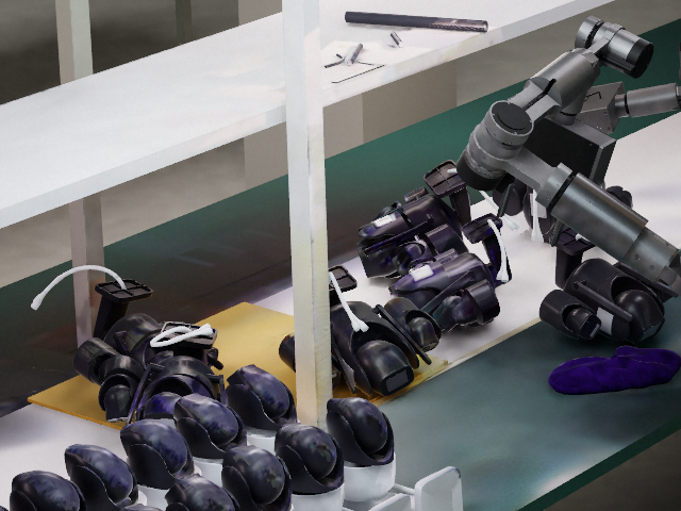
How much farther away does the point at x=617, y=85 sit than the upright post at pixel x=309, y=198? Answer in a sentence.
That's about 0.68 metres.

What's the range from the camera to the point at x=165, y=444? Answer in a sentence.
It's about 3.36 metres away.

From the viewpoint of this shot, is the point at x=40, y=417 under 7 metres away? (yes/no)
Yes

Give the 3D distance separating the upright post at pixel x=309, y=198 and the point at x=617, y=85. Tell me briefly.
Roughly 0.86 metres in a straight line.

Along the viewing direction, how far away is the point at x=624, y=348? Answer in a sentence.
It's about 3.93 metres away.

